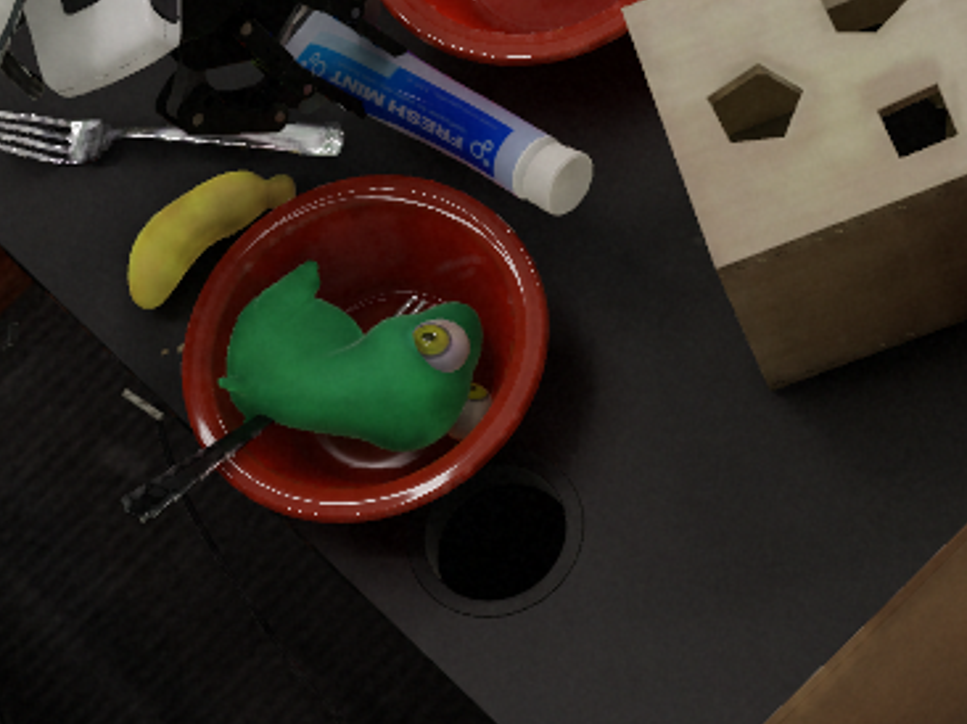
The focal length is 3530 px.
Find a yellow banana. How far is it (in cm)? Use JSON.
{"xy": [149, 289], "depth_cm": 173.0}
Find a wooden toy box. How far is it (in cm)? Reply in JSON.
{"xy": [830, 236], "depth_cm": 150.8}
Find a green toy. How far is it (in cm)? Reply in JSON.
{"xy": [405, 376], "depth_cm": 160.8}
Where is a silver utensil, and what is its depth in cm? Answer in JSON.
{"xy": [80, 154], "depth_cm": 179.8}
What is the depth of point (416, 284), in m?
1.71
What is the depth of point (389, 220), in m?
1.69
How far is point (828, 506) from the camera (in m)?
1.60
